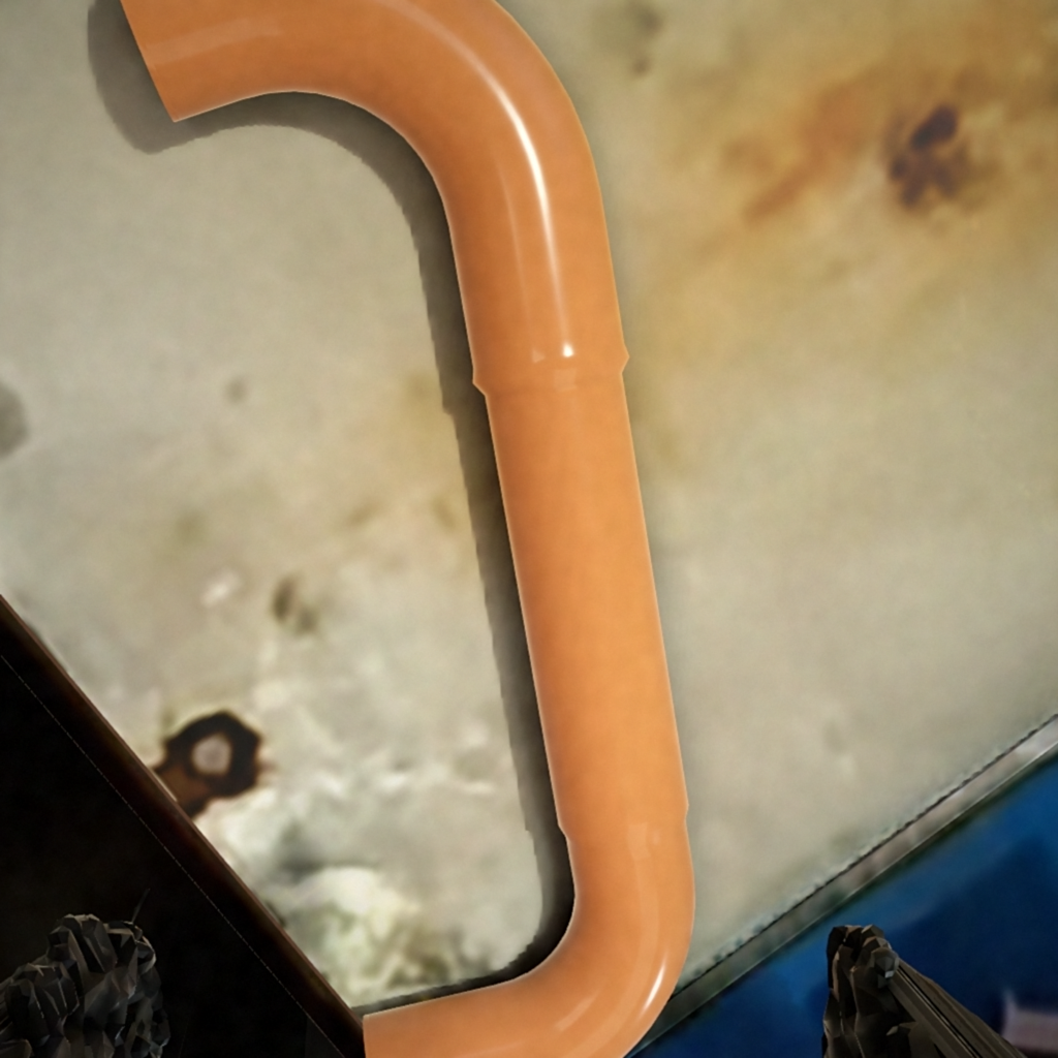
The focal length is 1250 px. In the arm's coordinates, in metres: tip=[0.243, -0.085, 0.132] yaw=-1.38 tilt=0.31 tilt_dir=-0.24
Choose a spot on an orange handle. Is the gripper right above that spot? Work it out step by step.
Orange handle: at (474, 94)
Going straight down, the gripper lands at: (411, 644)
Gap right in the picture ≈ 0.007 m
Gap up in the picture ≈ 0.088 m
Picture right, in the arm's axes = (cos(yaw), sin(yaw)) = (cos(-1.38), sin(-1.38)) = (0.190, -0.982)
Picture up, in the arm's axes = (-sin(yaw), cos(yaw)) = (0.982, 0.190)
Move = gap right × picture right + gap up × picture up = 0.007 × (0.190, -0.982) + 0.088 × (0.982, 0.190) = (0.088, 0.010) m
New position = tip + move = (0.243, -0.085) + (0.088, 0.010) = (0.331, -0.075) m
Distance to move = √(0.088² + 0.010²) = 0.089 m
Lined up (within 0.02 m)? 0.089 ≥ 0.02, so no
